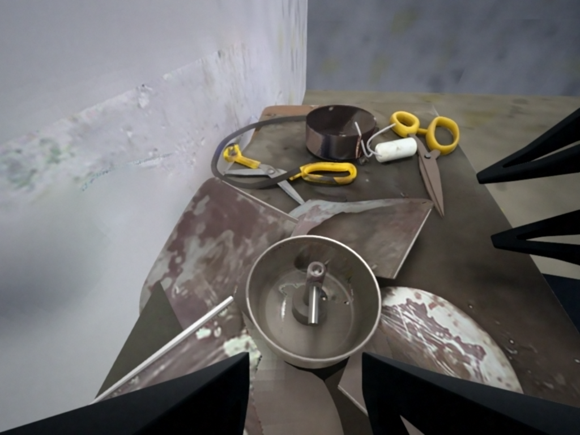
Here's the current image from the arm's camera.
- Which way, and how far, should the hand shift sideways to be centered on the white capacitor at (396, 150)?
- 5.8 inches right.
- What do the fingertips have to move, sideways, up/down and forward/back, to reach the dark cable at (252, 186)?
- 2.2 inches left; 3.7 inches up; 9.3 inches forward.
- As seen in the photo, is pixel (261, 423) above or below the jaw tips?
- Below.
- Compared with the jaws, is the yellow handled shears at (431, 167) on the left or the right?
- Right.
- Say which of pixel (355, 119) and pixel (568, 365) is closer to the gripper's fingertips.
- Pixel (568, 365).
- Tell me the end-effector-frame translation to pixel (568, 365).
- 7.9 inches right; 2.2 inches down; 3.8 inches forward.
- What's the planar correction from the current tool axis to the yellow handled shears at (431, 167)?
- 7.6 inches right; 4.9 inches up.
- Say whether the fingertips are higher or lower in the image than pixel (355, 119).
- Lower.
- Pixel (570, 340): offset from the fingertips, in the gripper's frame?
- 8.5 inches right; 1.7 inches down; 4.3 inches forward.
